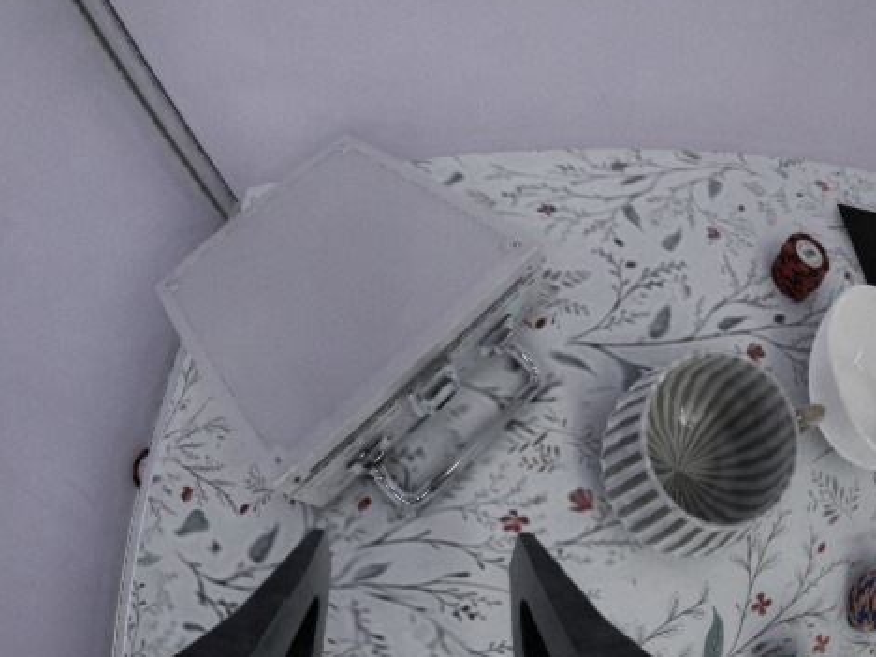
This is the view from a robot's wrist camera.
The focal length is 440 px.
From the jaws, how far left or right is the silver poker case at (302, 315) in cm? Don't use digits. Left seven centimetres
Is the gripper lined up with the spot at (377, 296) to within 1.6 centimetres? Nope
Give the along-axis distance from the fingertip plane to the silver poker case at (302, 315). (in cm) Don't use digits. Seventeen centimetres
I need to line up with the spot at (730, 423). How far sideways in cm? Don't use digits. Right eighteen centimetres
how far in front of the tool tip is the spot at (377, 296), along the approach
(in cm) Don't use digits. Seventeen centimetres
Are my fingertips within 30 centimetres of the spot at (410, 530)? Yep
